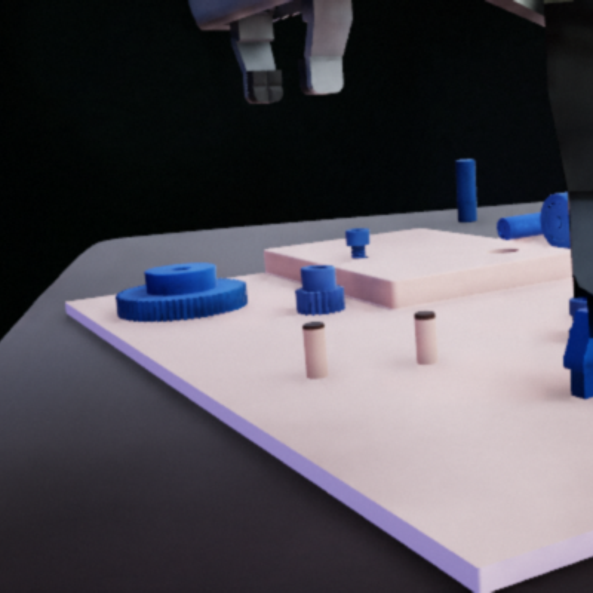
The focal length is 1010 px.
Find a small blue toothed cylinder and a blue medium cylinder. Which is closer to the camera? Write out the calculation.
Small blue toothed cylinder: pixel (320, 285), depth: about 45.3 cm
Blue medium cylinder: pixel (469, 187), depth: about 79.9 cm
Comparison: 45.3 < 79.9
Answer: small blue toothed cylinder
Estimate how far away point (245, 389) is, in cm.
34.0
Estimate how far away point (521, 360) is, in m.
0.352
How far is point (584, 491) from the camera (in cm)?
23.4
